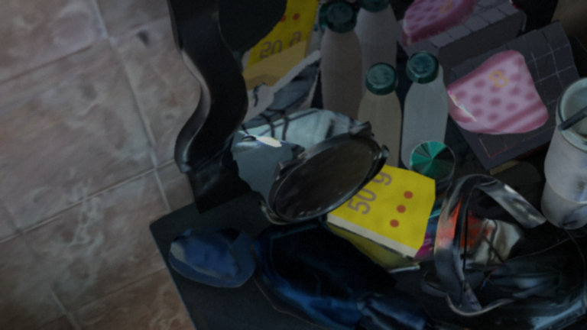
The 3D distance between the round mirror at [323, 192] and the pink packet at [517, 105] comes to 0.34 m.
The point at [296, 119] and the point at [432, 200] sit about 0.22 m from each other.
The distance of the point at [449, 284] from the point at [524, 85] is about 0.31 m.
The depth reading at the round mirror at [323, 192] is 1.33 m.
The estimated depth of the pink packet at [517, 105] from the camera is 1.49 m.
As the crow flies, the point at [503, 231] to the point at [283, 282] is 0.31 m.
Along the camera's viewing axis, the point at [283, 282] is 1.40 m out.
